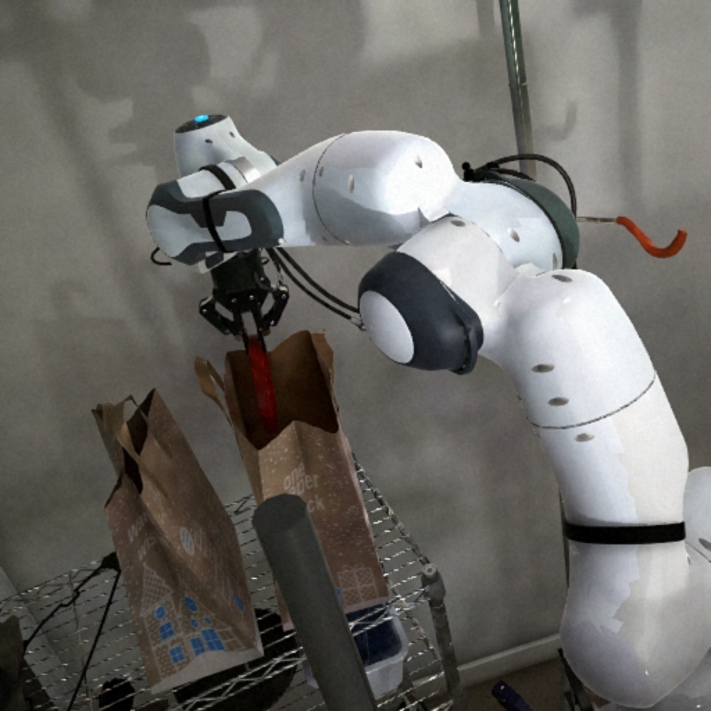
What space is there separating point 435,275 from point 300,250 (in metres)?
0.917

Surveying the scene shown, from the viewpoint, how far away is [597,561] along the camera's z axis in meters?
0.671

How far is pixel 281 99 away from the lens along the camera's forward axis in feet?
4.612

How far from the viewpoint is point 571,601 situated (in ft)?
2.263

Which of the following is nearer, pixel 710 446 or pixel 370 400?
pixel 370 400

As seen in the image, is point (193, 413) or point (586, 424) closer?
point (586, 424)

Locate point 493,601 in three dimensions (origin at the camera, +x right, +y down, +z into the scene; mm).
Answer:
(363, 647, 2149)

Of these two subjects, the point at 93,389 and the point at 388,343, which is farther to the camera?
the point at 93,389

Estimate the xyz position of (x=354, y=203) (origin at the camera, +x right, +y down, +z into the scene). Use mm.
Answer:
(-1, -135, 726)

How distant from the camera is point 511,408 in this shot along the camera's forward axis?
1845mm

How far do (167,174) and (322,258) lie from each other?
0.328m

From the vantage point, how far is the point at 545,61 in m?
1.471

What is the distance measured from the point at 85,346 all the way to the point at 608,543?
1.158m

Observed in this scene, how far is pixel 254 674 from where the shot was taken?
1.611m

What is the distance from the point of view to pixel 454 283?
658 mm

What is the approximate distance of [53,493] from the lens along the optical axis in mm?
1699

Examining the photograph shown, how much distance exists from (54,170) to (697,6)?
1174 mm
